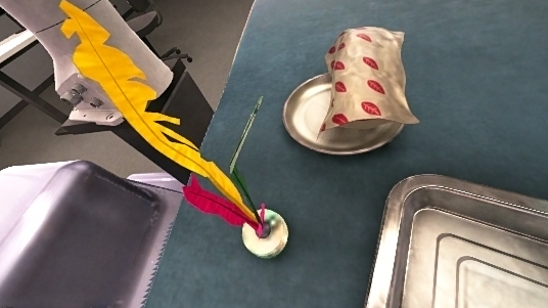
So how far away from us is the beige wrapped package at x=376, y=59 in this picture, in cm? Tell me briefly. -> Around 20.1 cm.
Which is nearest the camera out of the point at x=139, y=74 and the feather toy at x=267, y=229? Answer in a sentence. -> The point at x=139, y=74 sits closer.
Is the point at x=533, y=300 in excess of 30 cm from the lens? -> no
Work out how far the point at x=36, y=190 is from the camera's viewpoint. I need it in cm. Tell me briefly. -> Somewhere near 25.5 cm.
When you look at this photo, can you tell me which of the two, the point at x=72, y=206 or the point at x=526, y=212, is positioned farther away from the camera that took it? Answer in a sentence. -> The point at x=72, y=206 sits farther back.
Quick one: depth of the point at x=333, y=207, in cm? Tell me briefly. -> Approximately 18.9 cm.
quick q: the point at x=387, y=128 under 50 cm from the cam? -> yes
